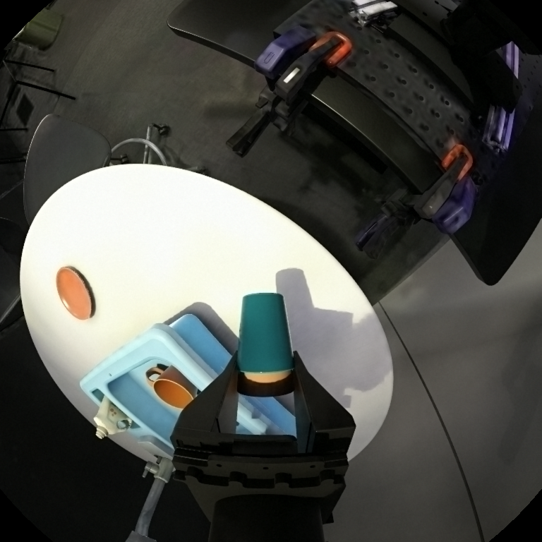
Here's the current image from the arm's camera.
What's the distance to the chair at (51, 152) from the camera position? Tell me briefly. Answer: Looks like 499 millimetres.
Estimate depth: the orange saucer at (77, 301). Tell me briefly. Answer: It's about 324 millimetres away.
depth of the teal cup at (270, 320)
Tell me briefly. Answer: Maybe 152 millimetres.
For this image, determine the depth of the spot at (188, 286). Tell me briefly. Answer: About 291 millimetres from the camera.
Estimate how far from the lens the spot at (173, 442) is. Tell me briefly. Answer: 89 millimetres from the camera.
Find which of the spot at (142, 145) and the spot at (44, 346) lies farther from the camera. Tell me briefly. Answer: The spot at (142, 145).
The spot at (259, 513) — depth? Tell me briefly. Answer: It's about 65 millimetres away.
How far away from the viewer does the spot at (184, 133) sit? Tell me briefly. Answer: Roughly 1176 millimetres.
